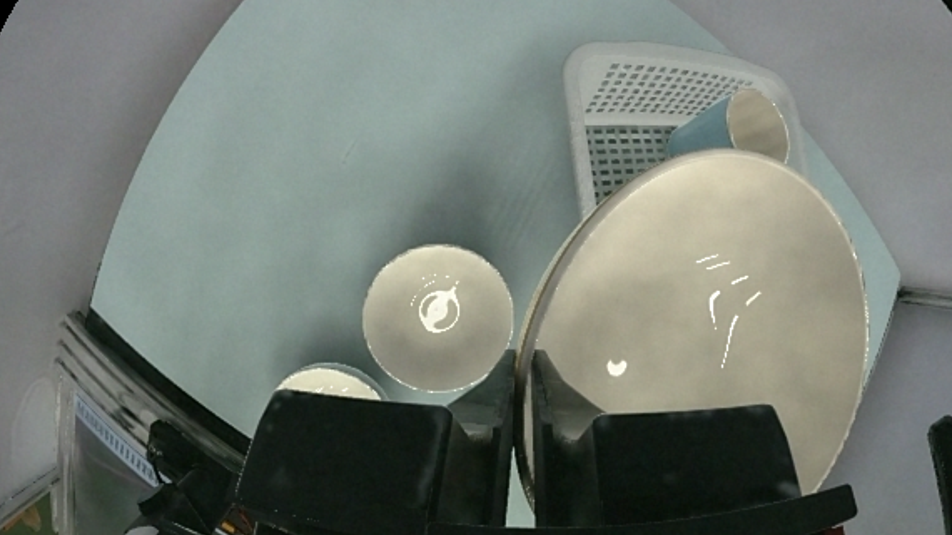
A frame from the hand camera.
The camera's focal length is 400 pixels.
For this frame, decide whether the end effector is aligned with the white plastic basket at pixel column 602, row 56 to within 50 mm. no
Determine if the end effector, advanced 86 mm along its pointing direction, would still be short of the small white bowl at pixel column 421, row 301. yes
need to line the fingers up with the small white bowl at pixel column 421, row 301, which way, left or right? left
